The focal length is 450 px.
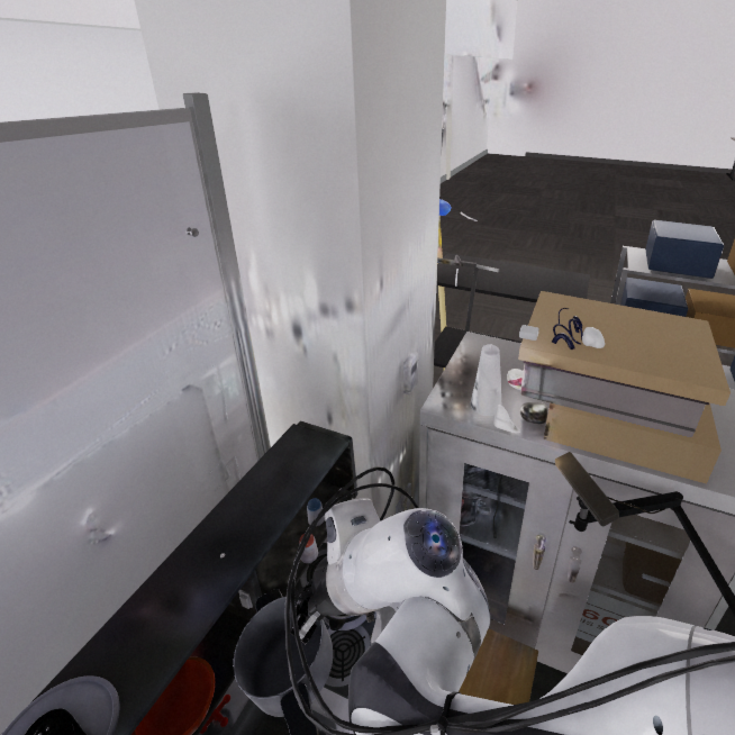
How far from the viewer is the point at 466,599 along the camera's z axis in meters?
0.528

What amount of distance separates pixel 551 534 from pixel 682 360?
26.01 inches

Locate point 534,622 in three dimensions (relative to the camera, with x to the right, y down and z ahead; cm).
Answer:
(60.2, 87.3, 164.3)

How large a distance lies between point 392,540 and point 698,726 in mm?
291

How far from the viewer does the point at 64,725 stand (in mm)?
675

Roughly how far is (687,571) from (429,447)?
77.4 centimetres

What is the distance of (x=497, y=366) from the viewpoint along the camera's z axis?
1208 mm

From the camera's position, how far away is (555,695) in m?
0.360

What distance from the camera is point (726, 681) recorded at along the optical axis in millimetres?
334

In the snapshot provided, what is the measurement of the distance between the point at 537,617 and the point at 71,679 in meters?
1.389

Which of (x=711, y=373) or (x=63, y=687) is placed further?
(x=711, y=373)

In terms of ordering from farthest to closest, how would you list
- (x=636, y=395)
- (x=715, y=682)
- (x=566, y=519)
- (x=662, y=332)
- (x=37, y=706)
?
(x=566, y=519), (x=662, y=332), (x=636, y=395), (x=37, y=706), (x=715, y=682)

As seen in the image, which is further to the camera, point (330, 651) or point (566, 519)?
point (566, 519)

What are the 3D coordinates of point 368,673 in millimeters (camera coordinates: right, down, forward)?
(10, 285, 486)

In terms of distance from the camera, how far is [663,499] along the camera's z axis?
40.98 inches

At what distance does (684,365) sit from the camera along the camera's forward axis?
38.16 inches

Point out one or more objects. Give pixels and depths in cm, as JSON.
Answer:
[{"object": "white tapered cylinder", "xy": [487, 380], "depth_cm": 122.7}]

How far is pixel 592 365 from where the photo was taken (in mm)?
1012
